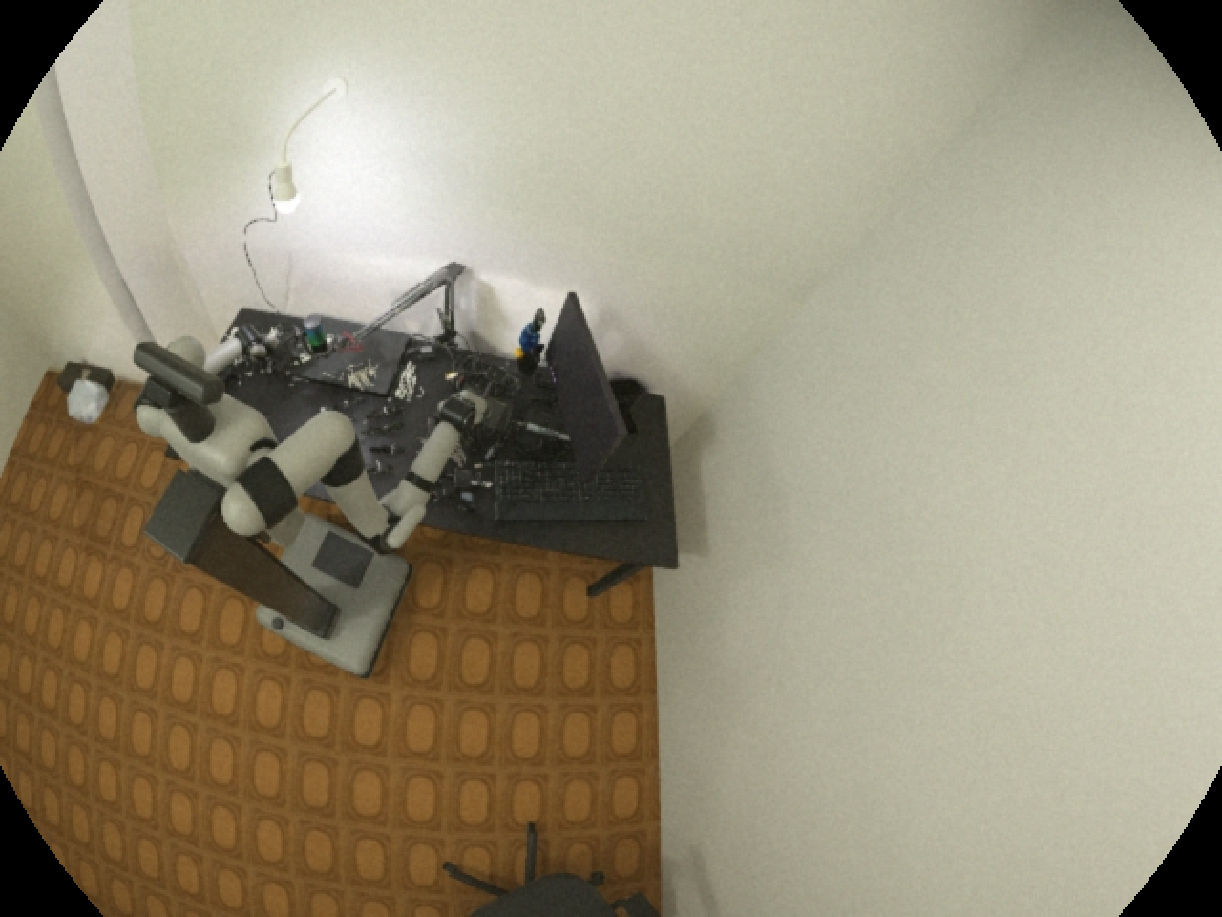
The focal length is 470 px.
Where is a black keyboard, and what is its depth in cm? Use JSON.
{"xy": [518, 493], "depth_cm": 127.8}
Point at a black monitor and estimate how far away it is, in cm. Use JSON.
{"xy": [590, 423], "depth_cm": 114.8}
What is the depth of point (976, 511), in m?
0.72
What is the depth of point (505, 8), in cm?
60.6
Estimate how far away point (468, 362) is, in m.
1.37
